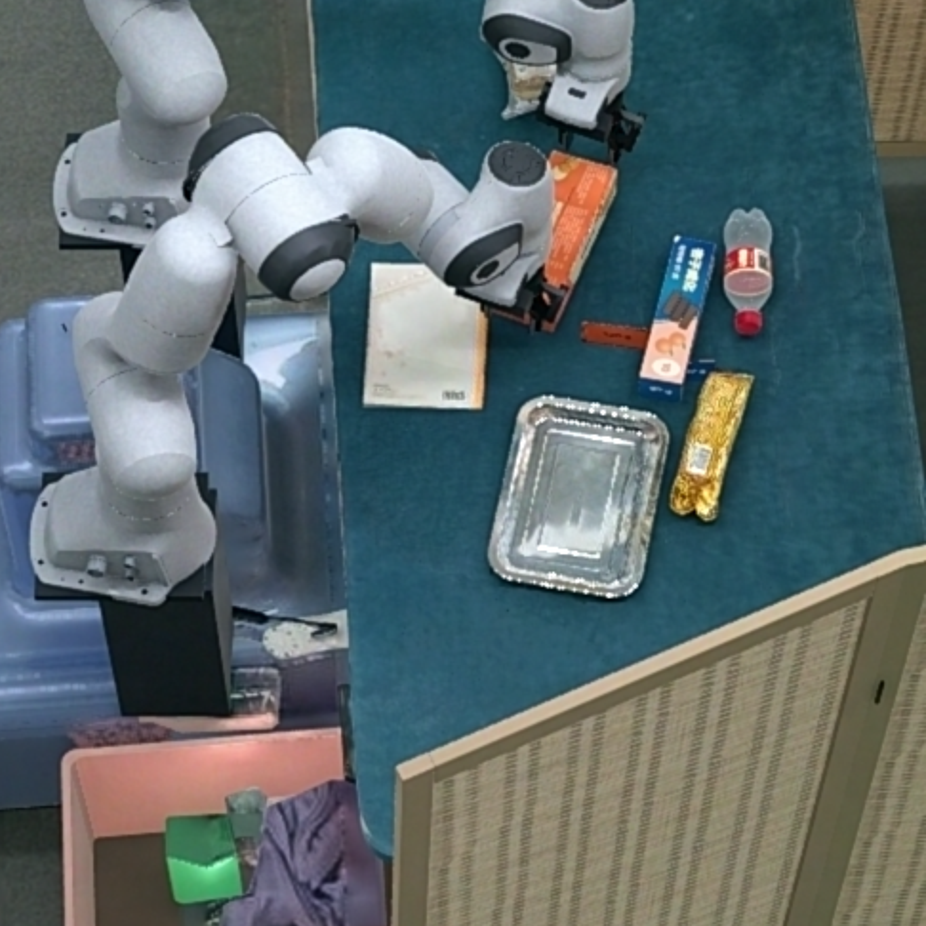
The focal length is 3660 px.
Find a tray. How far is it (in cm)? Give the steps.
Location: (572, 483)
Edges: (503, 481), (655, 511)
Span in pixels = √((655 − 503)² + (511 − 481)²) = 155 px
Physical span ≈ 18.7 cm
Depth = focal length × physical span / span in pixels = 3660 × 18.7 / 155 = 441.6 cm
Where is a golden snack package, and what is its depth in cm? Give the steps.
Location: (702, 437)
Edges: (686, 436), (731, 448)
Span in pixels = √((731 − 686)² + (448 − 436)²) = 47 px
Physical span ≈ 5.6 cm
Depth = focal length × physical span / span in pixels = 3660 × 5.6 / 47 = 436.1 cm
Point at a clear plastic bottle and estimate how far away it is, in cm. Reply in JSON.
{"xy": [740, 246], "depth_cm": 452.5}
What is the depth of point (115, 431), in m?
4.055
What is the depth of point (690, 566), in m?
4.377
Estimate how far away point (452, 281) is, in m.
4.219
